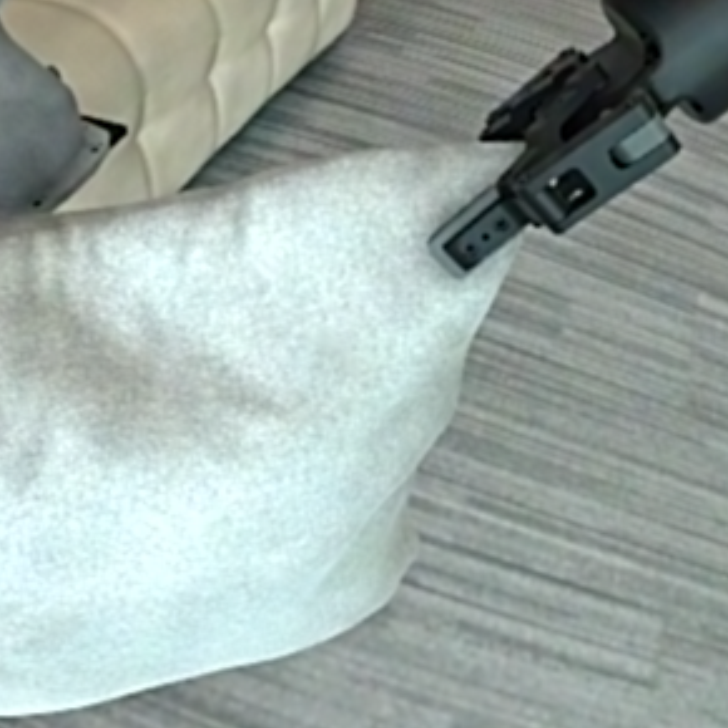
(1) Work out how far point <724, 726> is from the camera's viewpoint. (in m) Just the number.
Solution: 0.751
(2) Measured from the camera, is point <588, 279> farther than the light grey cushion near <106, 543>? True or false?
Solution: true
(3) How far off is point <686, 164> from whoever took this picture in m? Just the number.
Solution: 1.546
(4) Camera-to-point <36, 294> range in m? Just the number.
Solution: 0.299
(5) From where this photo was taken, how far away is point <227, 247> in m? Just the number.
Solution: 0.316
(6) does point <64, 525> sit further than 0.1 m away from the lens
True or false?
Solution: true
